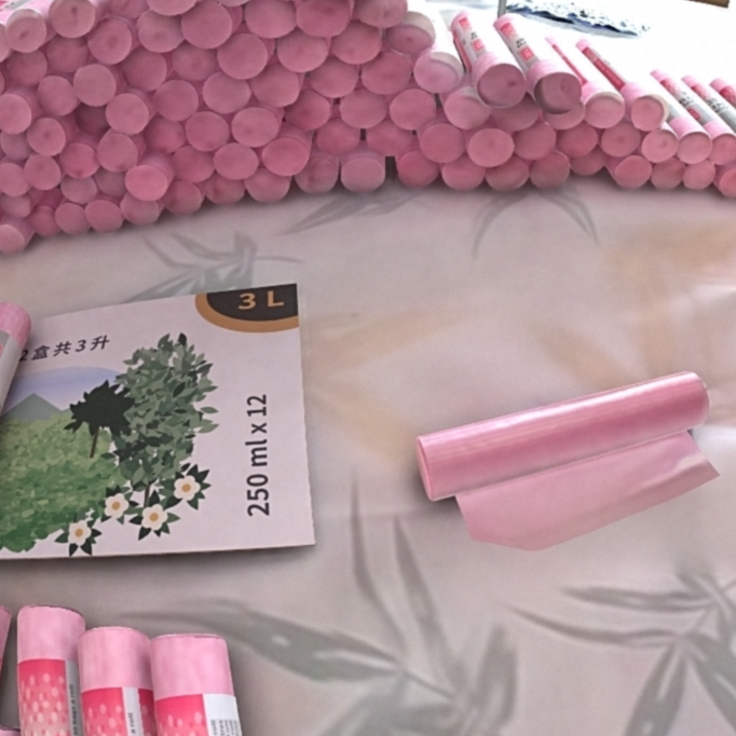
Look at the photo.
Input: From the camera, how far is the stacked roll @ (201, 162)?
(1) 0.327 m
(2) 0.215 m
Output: 1
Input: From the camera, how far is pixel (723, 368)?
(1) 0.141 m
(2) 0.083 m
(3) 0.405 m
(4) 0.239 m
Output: 4
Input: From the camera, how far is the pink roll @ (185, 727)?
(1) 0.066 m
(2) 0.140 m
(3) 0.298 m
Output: 2
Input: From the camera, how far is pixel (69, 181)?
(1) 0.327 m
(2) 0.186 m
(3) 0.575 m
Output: 1
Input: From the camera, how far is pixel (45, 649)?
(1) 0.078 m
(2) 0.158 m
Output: 2
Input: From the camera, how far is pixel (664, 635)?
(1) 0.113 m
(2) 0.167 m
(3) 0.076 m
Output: 2
